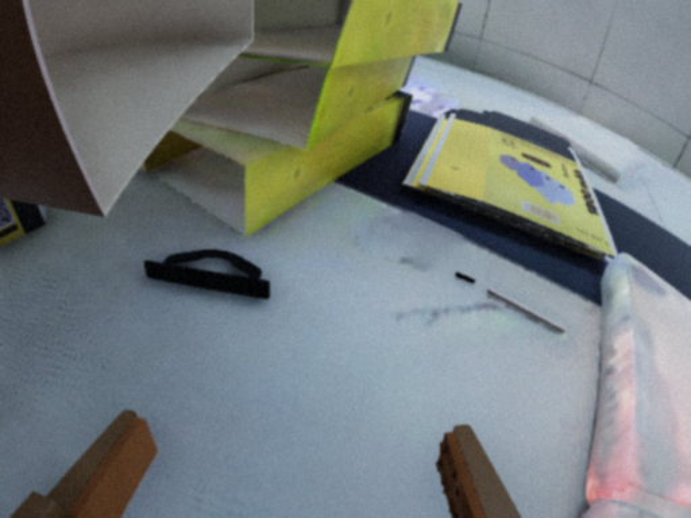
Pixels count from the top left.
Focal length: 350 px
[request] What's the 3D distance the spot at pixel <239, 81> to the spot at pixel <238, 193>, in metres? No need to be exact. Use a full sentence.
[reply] A straight line from the spot at pixel <239, 81> to the spot at pixel <238, 193> would be 0.11 metres long.
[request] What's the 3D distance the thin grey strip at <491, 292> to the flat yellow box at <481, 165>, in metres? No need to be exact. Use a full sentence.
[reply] A straight line from the thin grey strip at <491, 292> to the flat yellow box at <481, 165> would be 0.13 metres long.
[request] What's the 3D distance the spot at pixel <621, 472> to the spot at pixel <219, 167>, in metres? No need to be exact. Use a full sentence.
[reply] A straight line from the spot at pixel <621, 472> to the spot at pixel <219, 167> would be 0.28 metres long.
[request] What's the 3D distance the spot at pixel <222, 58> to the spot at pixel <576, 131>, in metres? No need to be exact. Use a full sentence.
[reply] A straight line from the spot at pixel <222, 58> to the spot at pixel <576, 131> would be 0.52 metres long.
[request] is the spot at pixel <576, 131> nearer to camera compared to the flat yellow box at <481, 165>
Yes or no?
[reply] No.
